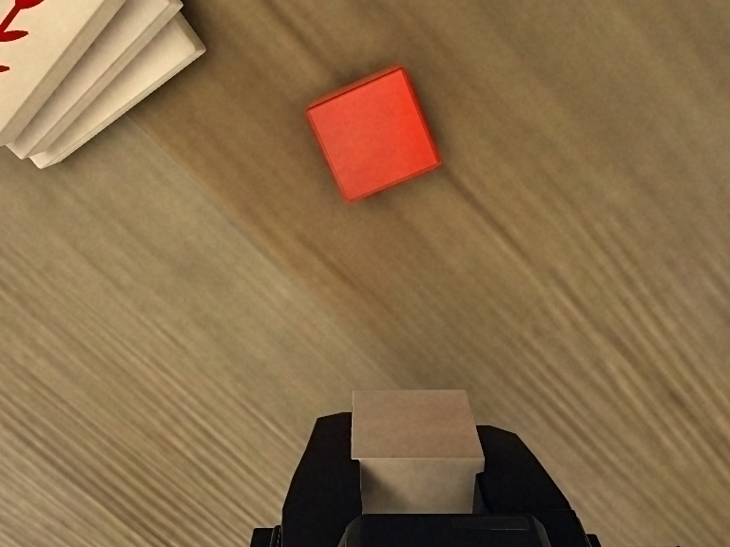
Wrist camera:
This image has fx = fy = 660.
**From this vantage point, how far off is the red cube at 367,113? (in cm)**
~17.8 cm.

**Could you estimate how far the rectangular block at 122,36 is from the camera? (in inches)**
~6.7 in.

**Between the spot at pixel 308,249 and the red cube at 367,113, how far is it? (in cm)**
~5.9 cm.

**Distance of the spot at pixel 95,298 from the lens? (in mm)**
~227 mm.

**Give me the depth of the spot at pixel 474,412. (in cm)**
~24.2 cm.

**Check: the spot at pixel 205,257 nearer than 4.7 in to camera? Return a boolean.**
False

